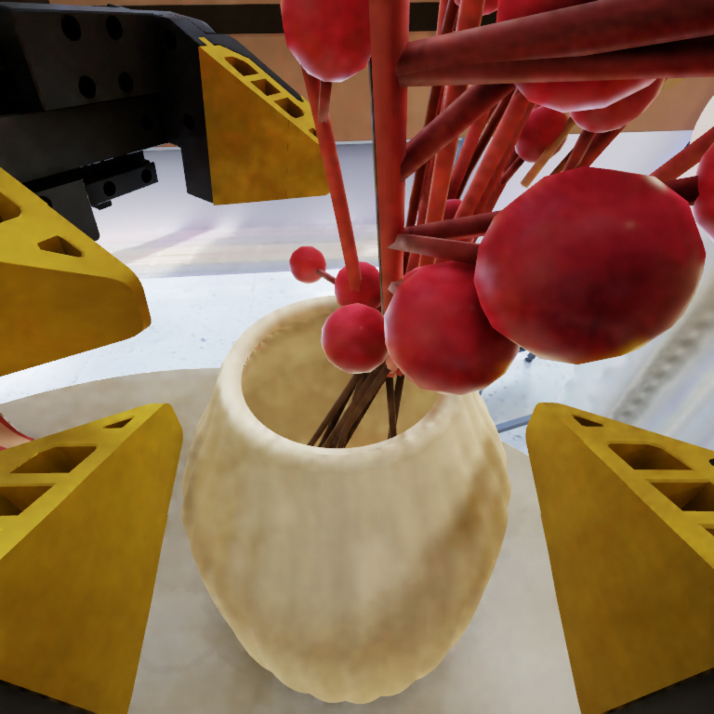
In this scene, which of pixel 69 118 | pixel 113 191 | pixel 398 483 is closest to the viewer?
pixel 398 483

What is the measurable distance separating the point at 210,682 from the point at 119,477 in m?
0.15

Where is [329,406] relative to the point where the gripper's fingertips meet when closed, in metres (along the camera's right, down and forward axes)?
(-0.013, 0.009, 0.084)

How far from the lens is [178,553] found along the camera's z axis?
0.21 meters

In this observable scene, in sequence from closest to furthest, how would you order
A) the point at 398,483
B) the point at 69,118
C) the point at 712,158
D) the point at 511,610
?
the point at 712,158 < the point at 398,483 < the point at 69,118 < the point at 511,610

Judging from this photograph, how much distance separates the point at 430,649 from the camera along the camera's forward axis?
0.355 feet

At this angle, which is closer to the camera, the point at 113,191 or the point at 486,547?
the point at 486,547

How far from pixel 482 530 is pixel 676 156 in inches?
3.40

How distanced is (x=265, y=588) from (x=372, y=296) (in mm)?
73

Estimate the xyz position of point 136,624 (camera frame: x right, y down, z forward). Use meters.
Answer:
(-0.048, 0.058, 0.081)

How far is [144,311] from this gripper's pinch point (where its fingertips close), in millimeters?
55

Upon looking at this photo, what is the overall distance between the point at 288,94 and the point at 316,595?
0.17 m

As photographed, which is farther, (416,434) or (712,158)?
(416,434)

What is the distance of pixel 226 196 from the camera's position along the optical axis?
16.9 centimetres

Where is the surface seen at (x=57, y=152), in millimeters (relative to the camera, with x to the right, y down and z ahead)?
(-101, -69, 127)

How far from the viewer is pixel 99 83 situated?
5.01 inches

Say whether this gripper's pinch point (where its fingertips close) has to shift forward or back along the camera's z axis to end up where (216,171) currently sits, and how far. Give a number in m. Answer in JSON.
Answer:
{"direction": "forward", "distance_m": 0.062}

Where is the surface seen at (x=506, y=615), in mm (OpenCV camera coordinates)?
(72, 126, 183)

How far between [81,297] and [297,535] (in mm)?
65

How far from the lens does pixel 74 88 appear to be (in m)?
0.12

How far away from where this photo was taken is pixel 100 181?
0.496 feet

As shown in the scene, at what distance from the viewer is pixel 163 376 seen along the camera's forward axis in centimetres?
31.1

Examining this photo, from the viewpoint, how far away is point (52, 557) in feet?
0.19

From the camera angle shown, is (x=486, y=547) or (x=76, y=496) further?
(x=486, y=547)

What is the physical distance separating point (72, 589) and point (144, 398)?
259 mm

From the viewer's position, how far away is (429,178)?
3.61 inches

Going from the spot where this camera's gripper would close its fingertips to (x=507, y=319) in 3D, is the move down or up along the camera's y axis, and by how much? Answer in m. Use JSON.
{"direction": "up", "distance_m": 0.018}
